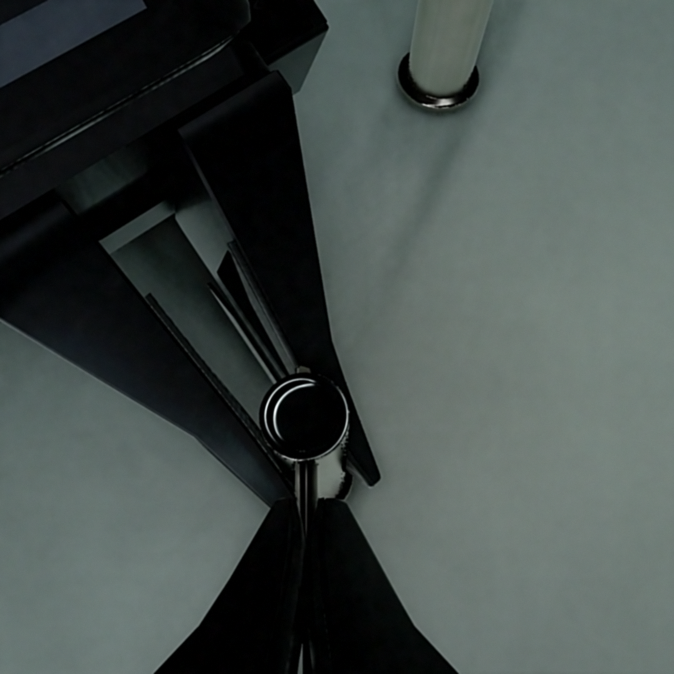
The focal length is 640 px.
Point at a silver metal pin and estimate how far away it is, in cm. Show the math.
Pixel: (454, 80)
Edges: (410, 47), (476, 58)
Span in the image = √((476 − 410)² + (58 − 47)²) = 67 px
Real span ≈ 1.9 cm
Distance = focal length × real span ÷ span in the image = 640 × 1.9 ÷ 67 = 18.1 cm
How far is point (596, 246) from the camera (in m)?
0.182
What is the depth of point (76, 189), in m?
0.102
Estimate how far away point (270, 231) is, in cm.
11.0
